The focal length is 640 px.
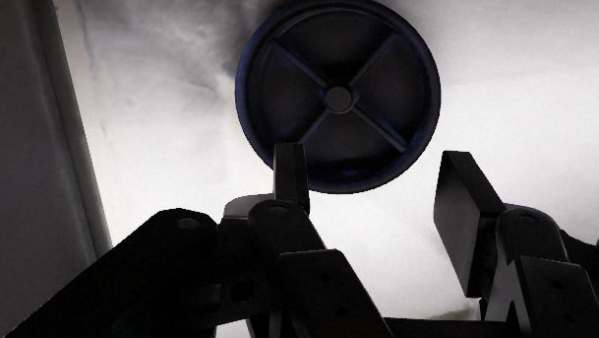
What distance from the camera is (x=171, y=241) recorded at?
0.380 feet

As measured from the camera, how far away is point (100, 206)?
0.29 metres

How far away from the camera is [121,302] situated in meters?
0.10

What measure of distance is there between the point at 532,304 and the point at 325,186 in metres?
0.17

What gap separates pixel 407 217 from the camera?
302mm

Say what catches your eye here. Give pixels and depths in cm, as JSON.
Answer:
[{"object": "black sink stopper", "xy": [355, 58], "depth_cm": 26.3}]

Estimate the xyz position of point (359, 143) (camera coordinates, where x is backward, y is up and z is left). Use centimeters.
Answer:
(-27.4, 1.1, -2.6)

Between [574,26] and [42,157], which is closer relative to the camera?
[42,157]

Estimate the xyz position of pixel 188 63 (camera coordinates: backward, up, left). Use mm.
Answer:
(-271, 45, 47)

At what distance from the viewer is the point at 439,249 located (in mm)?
308

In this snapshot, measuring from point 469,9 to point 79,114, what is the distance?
17.3cm

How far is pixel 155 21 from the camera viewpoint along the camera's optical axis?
0.868 ft

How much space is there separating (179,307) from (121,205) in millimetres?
172

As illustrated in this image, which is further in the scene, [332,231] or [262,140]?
[332,231]

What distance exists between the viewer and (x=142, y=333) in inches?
4.12

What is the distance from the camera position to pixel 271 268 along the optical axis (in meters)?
0.11

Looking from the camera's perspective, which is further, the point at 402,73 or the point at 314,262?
the point at 402,73

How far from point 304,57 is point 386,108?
0.04 meters
